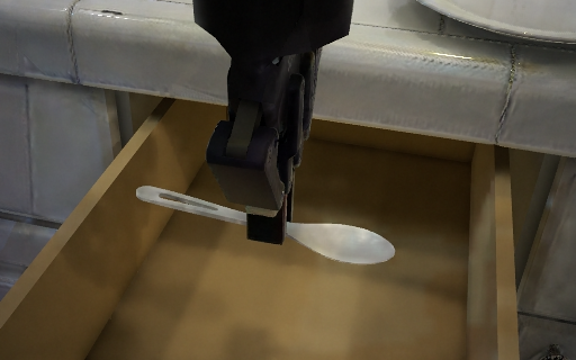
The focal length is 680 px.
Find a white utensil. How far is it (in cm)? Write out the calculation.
Position in the image: (343, 244)
Edges: (285, 234), (394, 252)
Span in pixels = √((394 − 285)² + (252 − 234)²) = 110 px
Physical span ≈ 6.2 cm
Depth = focal length × physical span ÷ span in pixels = 680 × 6.2 ÷ 110 = 38.3 cm
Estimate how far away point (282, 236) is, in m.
0.38
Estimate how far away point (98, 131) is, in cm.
56.0
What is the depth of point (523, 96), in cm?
44.5
